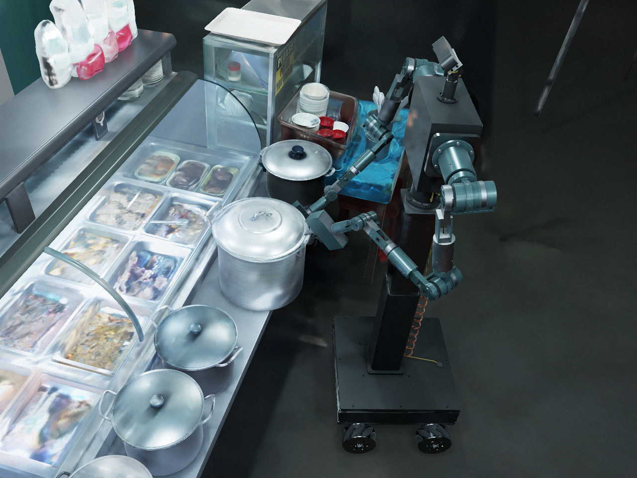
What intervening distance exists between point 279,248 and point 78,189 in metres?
0.744

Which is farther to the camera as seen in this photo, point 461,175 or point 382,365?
point 382,365

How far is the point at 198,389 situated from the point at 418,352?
4.492 ft

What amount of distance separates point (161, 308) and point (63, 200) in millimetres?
502

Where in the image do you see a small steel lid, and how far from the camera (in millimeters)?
[299, 154], 2792 millimeters

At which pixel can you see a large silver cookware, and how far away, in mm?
(273, 235), 2217 mm

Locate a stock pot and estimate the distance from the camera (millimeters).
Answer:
(184, 451), 1805 millimeters

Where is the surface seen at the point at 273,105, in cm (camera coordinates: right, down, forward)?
(-22.0, -64.9, 285.4)

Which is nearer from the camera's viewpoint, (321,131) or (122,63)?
(122,63)

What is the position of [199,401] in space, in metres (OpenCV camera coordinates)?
(-0.371, 0.505, 1.820)

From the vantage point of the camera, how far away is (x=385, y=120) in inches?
95.72

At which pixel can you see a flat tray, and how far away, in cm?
(229, 24), 282.0 cm

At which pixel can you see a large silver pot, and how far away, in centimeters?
(269, 287), 227.3 centimeters

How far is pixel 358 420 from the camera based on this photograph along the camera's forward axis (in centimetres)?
270.6

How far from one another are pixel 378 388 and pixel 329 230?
999mm

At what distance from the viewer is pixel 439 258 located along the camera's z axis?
1794 mm

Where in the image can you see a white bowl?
(320, 89)

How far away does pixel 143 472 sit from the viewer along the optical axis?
168.9cm

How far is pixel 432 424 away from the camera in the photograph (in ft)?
8.938

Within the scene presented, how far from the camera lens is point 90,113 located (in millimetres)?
2139

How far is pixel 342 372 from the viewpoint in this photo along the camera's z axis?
109.62 inches

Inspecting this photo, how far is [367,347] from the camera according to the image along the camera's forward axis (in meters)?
2.889
